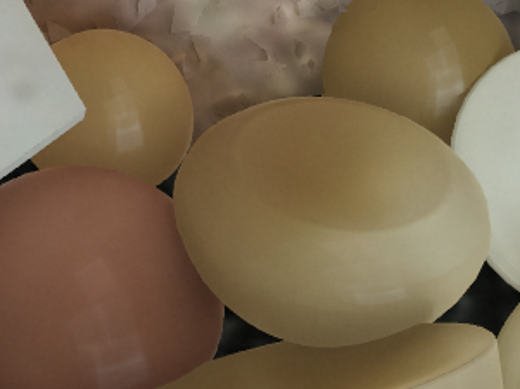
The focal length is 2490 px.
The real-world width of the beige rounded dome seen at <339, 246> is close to 4.6 cm.
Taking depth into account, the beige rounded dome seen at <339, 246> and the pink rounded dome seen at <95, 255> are 3.7 cm apart.
